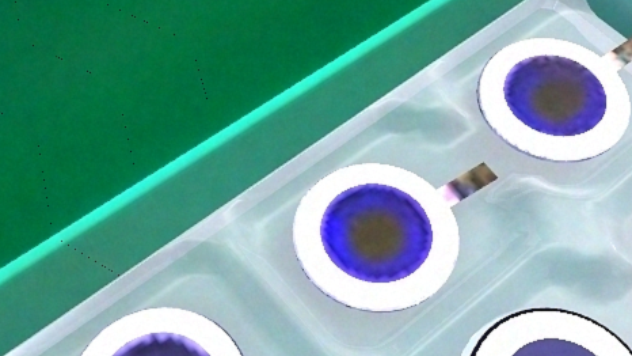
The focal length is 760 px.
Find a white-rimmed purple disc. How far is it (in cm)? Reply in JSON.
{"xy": [364, 219], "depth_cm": 19.6}
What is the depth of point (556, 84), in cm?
21.5
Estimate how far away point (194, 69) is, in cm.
23.8
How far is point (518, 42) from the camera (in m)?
0.22
